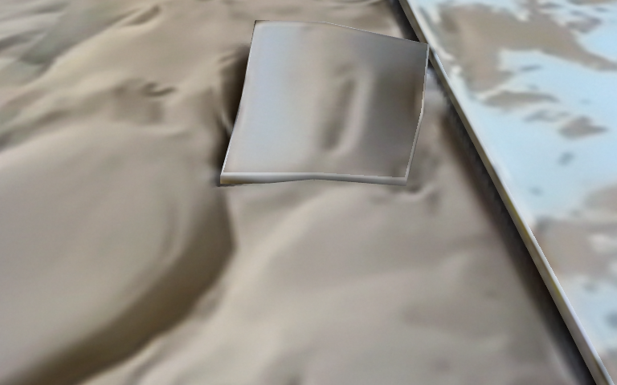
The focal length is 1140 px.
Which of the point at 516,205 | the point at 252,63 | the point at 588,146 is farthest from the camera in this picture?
the point at 252,63

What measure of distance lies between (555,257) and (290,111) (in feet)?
0.46

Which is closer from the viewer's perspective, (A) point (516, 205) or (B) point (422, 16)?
(A) point (516, 205)

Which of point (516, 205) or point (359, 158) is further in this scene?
point (359, 158)

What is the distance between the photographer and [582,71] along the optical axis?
52.2cm

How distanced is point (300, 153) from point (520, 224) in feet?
0.32

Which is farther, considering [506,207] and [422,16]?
[422,16]

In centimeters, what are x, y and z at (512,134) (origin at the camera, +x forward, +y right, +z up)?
(48.0, 8.6, 2.5)

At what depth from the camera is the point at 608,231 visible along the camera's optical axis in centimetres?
42.3

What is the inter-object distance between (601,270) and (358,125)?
13.0 centimetres

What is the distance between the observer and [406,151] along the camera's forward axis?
1.555ft

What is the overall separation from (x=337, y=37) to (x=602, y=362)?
0.23 m

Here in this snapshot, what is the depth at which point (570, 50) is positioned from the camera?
53.7 cm

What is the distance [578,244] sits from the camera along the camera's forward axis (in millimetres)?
417

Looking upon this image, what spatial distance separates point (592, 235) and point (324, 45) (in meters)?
0.17

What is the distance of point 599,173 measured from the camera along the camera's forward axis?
1.491ft

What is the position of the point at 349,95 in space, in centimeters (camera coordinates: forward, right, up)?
(50.4, 1.8, 4.3)

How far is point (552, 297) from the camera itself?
40.4 cm

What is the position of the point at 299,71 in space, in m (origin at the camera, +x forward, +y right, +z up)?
(0.515, -0.004, 0.055)

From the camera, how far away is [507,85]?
1.688 ft

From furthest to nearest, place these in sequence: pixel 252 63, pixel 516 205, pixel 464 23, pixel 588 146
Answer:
1. pixel 464 23
2. pixel 252 63
3. pixel 588 146
4. pixel 516 205

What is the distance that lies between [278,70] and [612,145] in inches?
5.92

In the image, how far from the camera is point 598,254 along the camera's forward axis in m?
0.41
